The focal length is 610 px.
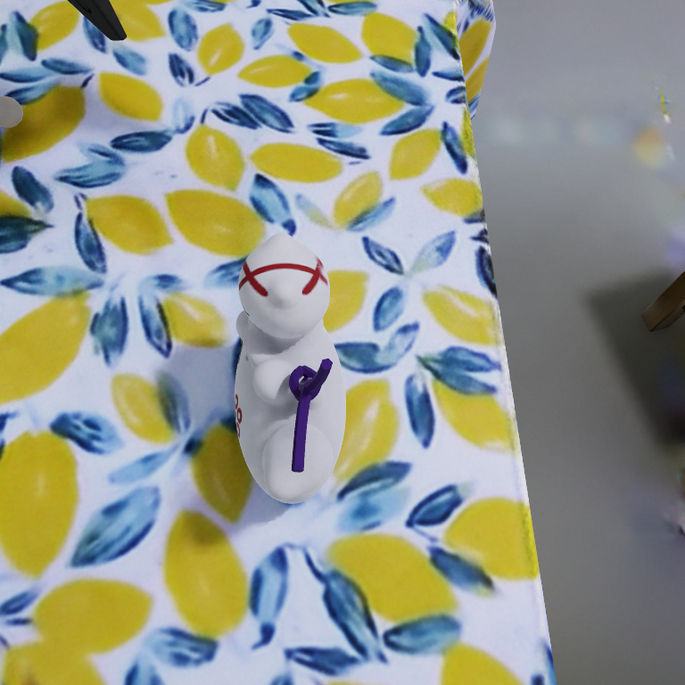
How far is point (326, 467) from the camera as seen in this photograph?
0.258 meters

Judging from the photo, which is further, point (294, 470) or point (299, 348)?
point (299, 348)

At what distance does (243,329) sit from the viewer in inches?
12.07

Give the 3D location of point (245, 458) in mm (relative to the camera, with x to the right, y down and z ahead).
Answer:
(-47, 56, 295)

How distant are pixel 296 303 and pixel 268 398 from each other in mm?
45

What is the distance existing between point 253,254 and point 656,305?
3.706ft

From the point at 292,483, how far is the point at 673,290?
110.3cm

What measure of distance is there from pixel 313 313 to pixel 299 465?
72 millimetres

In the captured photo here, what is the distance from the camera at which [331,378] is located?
0.291m

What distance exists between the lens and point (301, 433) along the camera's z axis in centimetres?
22.9

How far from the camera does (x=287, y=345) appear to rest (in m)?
0.286

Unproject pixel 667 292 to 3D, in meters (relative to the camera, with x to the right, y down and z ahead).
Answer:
(0.617, -0.094, 1.153)

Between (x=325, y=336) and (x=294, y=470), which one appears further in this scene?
(x=325, y=336)

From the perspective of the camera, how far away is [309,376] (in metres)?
0.263

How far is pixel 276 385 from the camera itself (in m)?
0.267

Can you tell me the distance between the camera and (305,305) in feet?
0.861

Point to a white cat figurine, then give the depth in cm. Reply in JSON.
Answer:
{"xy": [284, 334], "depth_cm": 27.1}

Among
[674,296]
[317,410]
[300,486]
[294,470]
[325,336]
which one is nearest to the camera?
[294,470]
